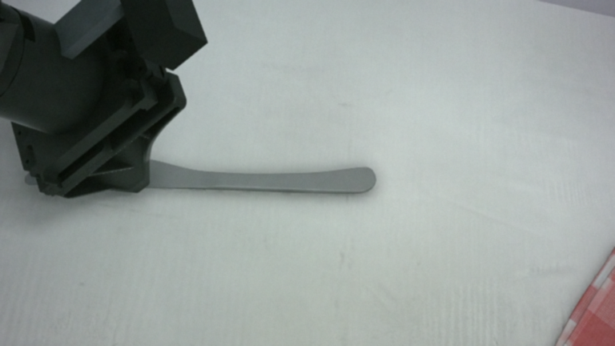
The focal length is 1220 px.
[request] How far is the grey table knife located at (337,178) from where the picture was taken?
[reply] 80.1 cm
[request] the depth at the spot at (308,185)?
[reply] 79.2 cm
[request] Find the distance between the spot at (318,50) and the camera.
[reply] 86.9 cm
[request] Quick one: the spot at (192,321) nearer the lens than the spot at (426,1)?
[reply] yes
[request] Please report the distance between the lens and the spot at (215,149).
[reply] 79.9 cm
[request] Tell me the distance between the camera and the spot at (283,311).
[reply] 74.2 cm
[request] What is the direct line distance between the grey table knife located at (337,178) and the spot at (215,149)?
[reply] 8.2 cm
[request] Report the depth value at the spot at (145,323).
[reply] 71.7 cm
